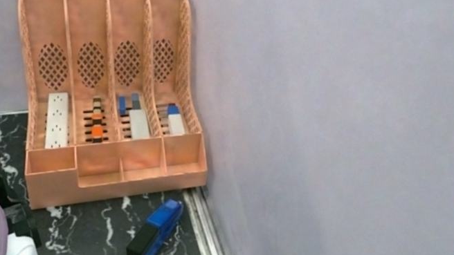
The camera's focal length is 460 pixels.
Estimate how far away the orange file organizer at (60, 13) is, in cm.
96.2
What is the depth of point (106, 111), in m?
1.07
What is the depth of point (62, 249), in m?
0.78
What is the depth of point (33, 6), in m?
0.93
